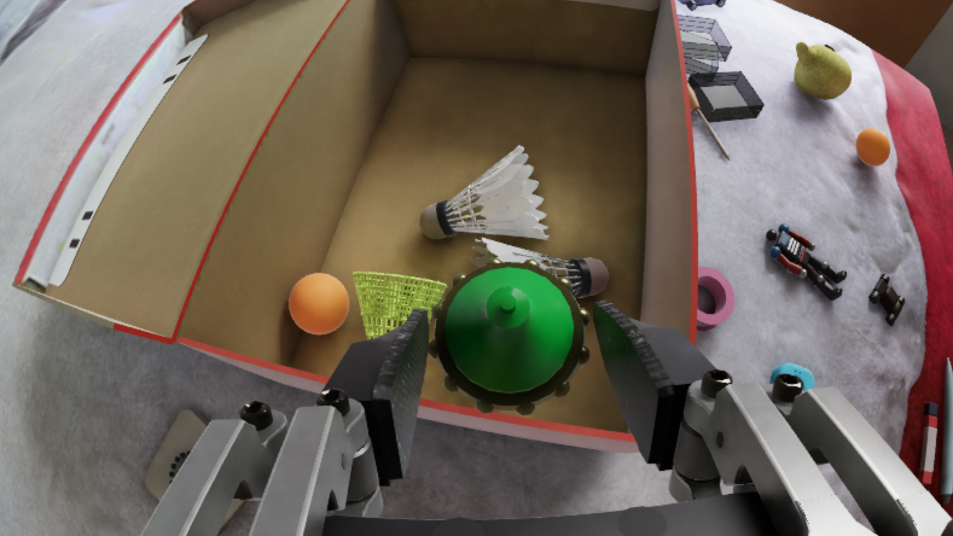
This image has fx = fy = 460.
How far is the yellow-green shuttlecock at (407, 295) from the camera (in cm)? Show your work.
True size ≈ 5.1 cm
Endpoints: (360, 305), (445, 288)
Size in pixels = √((445 - 360)² + (305 - 288)²) = 87 px
Distance from the camera = focal length · true size / size in pixels = 460 · 5.1 / 87 = 27.0 cm
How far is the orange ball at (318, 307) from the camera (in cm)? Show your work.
True size ≈ 3.9 cm
Endpoints: (318, 273), (318, 334)
Size in pixels = 334 - 273 = 61 px
Distance from the camera = focal length · true size / size in pixels = 460 · 3.9 / 61 = 29.4 cm
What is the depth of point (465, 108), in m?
0.36
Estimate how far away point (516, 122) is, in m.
0.35
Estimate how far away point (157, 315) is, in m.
0.20
